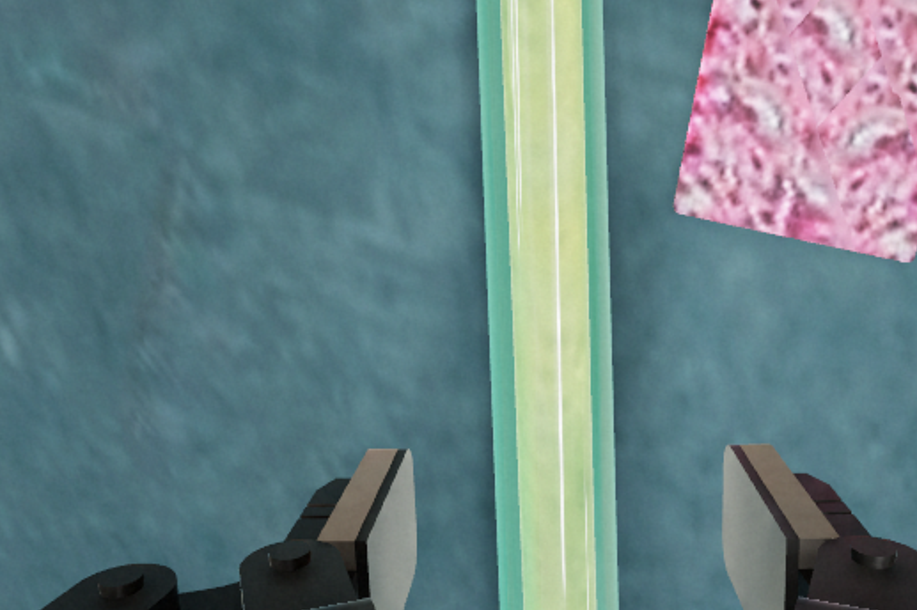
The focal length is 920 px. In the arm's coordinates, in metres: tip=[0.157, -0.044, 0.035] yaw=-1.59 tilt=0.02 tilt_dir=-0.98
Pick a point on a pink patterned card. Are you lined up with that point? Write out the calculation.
Pink patterned card: at (788, 155)
Going straight down, the gripper lands at: (558, 424)
Offset right in the image ≈ 0.055 m
Offset up in the image ≈ 0.053 m
Image right, in the arm's axes = (cos(yaw), sin(yaw)) = (cos(-1.59), sin(-1.59)) = (-0.019, -1.000)
Image up, in the arm's axes = (-sin(yaw), cos(yaw)) = (1.000, -0.019)
Move = offset right × image right + offset up × image up = 0.055 × (-0.019, -1.000) + 0.053 × (1.000, -0.019) = (0.052, -0.056) m
New position = tip + move = (0.157, -0.044) + (0.052, -0.056) = (0.209, -0.100) m
Distance to move = √(0.052² + (-0.056)²) = 0.076 m
Lined up (within 0.02 m)? 0.076 ≥ 0.02, so no
